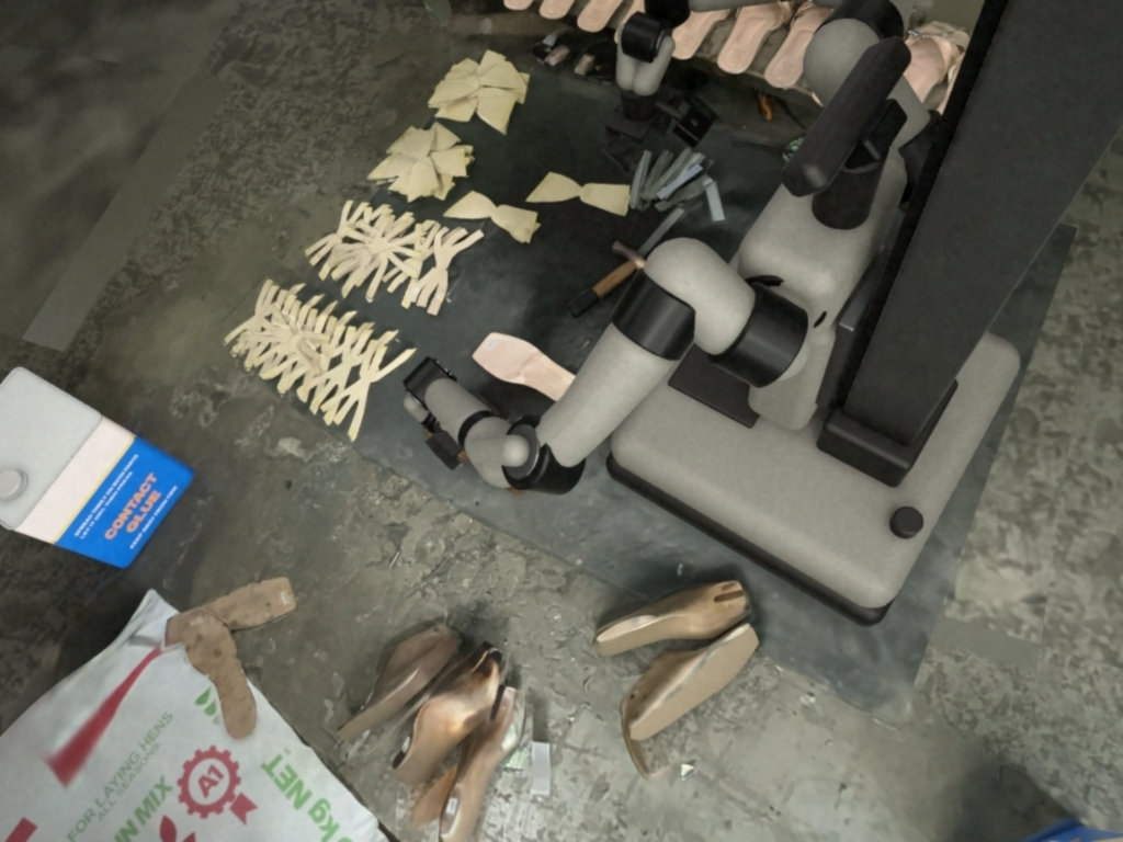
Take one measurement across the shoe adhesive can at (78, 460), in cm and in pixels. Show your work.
Real size ≈ 22.0 cm
Opposite edges: (34, 537), (105, 416)
Size in pixels = √((105 - 34)² + (537 - 416)²) = 140 px
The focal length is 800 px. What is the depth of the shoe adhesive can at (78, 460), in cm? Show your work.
Distance from the camera = focal length · real size / size in pixels = 800 · 22.0 / 140 = 125.7 cm
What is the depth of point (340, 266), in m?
1.68
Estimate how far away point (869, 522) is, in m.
1.12
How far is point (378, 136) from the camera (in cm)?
182.2
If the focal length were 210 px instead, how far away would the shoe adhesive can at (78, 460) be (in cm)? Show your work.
Distance from the camera = focal length · real size / size in pixels = 210 · 22.0 / 140 = 33.0 cm
